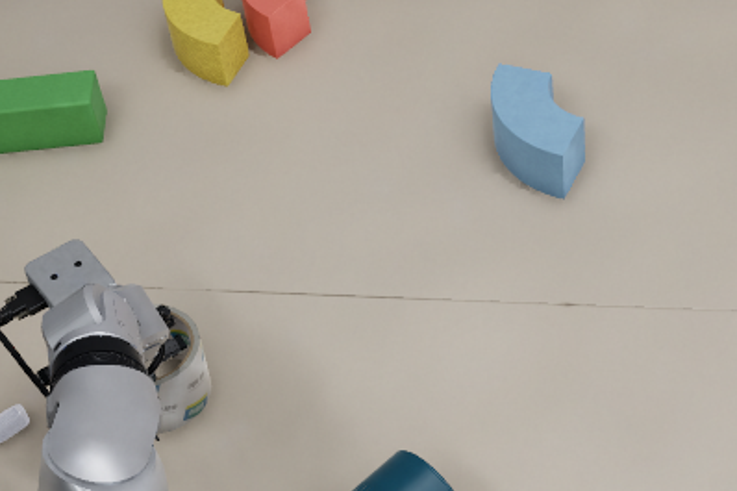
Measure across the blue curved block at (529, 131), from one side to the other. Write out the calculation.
Real size ≈ 8.0 cm
Edge pixels: (494, 131), (585, 131)
Size in the image = 585 − 494 = 91 px
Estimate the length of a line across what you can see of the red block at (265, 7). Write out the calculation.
Real size ≈ 5.9 cm
Edge pixels: (244, 12), (305, 0)
Size in the image = √((305 − 244)² + (12 − 0)²) = 62 px
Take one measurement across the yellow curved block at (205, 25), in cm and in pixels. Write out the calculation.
Real size ≈ 7.1 cm
Edge pixels: (170, 35), (240, 17)
Size in the image = √((240 − 170)² + (35 − 17)²) = 72 px
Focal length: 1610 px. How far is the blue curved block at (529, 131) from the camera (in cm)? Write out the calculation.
Depth = focal length × real size ÷ size in the image = 1610 × 8.0 ÷ 91 = 141.5 cm
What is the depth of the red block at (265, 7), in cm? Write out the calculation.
Depth = focal length × real size ÷ size in the image = 1610 × 5.9 ÷ 62 = 153.2 cm
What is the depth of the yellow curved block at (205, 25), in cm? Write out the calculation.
Depth = focal length × real size ÷ size in the image = 1610 × 7.1 ÷ 72 = 158.8 cm
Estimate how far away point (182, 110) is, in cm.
151.8
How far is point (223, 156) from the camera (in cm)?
147.0
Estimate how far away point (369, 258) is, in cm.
136.8
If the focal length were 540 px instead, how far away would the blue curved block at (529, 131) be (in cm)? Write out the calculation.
Depth = focal length × real size ÷ size in the image = 540 × 8.0 ÷ 91 = 47.5 cm
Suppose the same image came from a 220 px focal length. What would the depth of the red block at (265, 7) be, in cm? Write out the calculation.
Depth = focal length × real size ÷ size in the image = 220 × 5.9 ÷ 62 = 20.9 cm
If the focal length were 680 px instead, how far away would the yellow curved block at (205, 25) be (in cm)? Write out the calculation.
Depth = focal length × real size ÷ size in the image = 680 × 7.1 ÷ 72 = 67.1 cm
